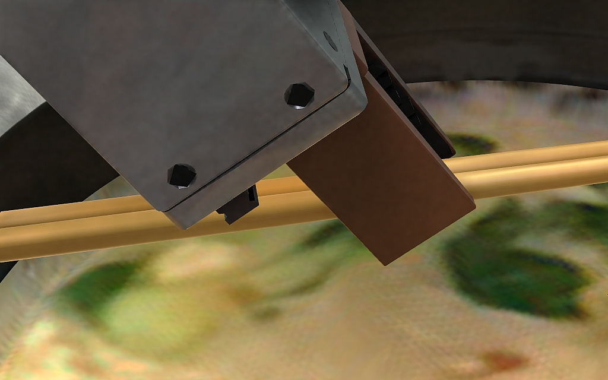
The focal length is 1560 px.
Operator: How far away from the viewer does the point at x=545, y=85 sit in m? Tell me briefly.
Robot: 0.519 metres, roughly.
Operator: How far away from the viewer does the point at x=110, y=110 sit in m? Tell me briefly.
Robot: 0.274 metres, roughly.
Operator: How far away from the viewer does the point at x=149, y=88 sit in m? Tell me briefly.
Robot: 0.273 metres, roughly.
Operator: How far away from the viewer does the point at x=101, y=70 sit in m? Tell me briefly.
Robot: 0.269 metres, roughly.
